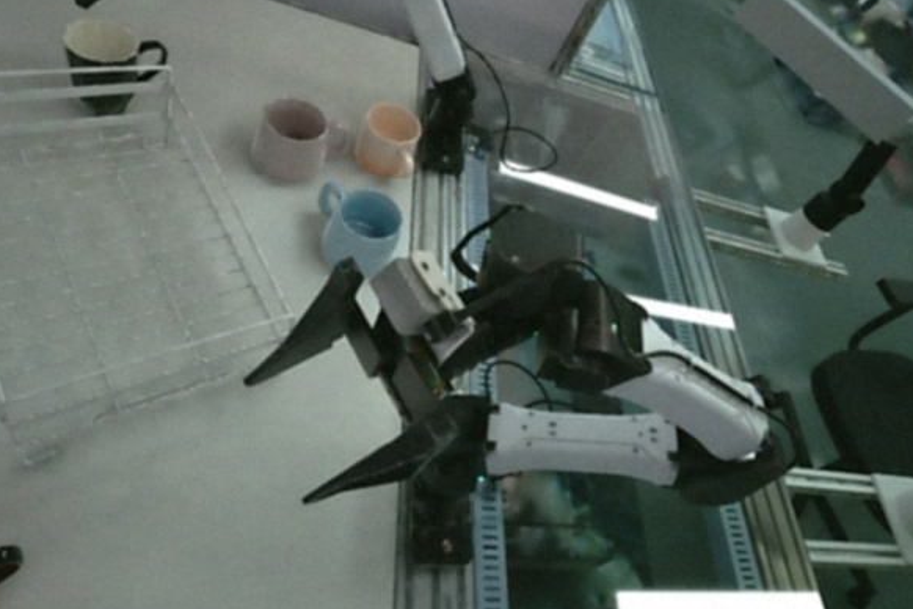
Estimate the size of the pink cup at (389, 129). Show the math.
True size: about 11.9 cm
Endpoints: (381, 177), (394, 103)
Size in the image = sqrt((394 - 381)^2 + (177 - 103)^2) = 75 px
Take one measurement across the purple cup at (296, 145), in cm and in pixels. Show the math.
True size: about 12.4 cm
Endpoints: (279, 181), (316, 107)
Size in the image = sqrt((316 - 279)^2 + (181 - 107)^2) = 83 px
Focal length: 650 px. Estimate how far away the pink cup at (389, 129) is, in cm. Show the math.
Distance = focal length * true size / size in the image = 650 * 11.9 / 75 = 103.1 cm
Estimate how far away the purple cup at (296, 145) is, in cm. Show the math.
Distance = focal length * true size / size in the image = 650 * 12.4 / 83 = 97.1 cm
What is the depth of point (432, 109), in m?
1.174
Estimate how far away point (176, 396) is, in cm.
67.7
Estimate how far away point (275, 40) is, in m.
1.151
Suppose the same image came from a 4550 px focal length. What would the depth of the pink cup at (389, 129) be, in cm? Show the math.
Distance = focal length * true size / size in the image = 4550 * 11.9 / 75 = 721.9 cm
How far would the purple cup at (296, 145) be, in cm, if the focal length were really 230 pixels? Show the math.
Distance = focal length * true size / size in the image = 230 * 12.4 / 83 = 34.4 cm
